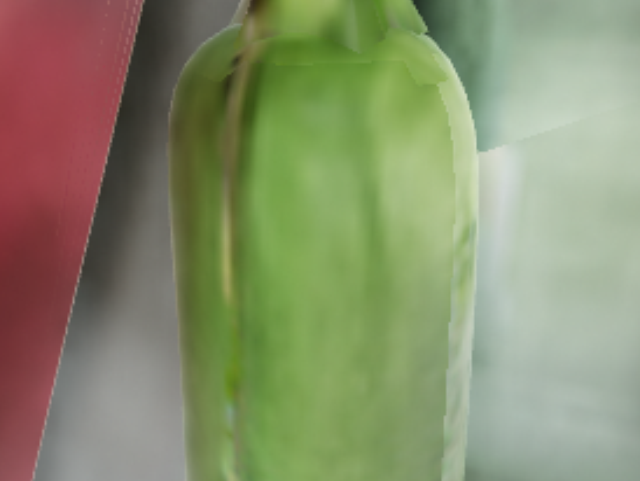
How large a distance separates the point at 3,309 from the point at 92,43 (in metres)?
0.05

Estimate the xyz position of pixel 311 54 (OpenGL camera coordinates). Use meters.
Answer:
(-0.001, 0.028, -0.115)

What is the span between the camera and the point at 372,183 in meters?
0.12

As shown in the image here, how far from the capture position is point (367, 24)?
116 mm

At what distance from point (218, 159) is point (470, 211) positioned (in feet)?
0.14

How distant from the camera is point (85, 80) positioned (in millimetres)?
119

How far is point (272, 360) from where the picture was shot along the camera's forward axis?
12.7 centimetres

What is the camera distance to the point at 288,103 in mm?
112

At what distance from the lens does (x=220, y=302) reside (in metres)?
0.13

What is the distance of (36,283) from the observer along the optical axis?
136mm

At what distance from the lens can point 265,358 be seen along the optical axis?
12.8 centimetres

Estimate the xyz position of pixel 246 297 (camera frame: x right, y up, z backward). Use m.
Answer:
(-0.012, -0.009, -0.124)
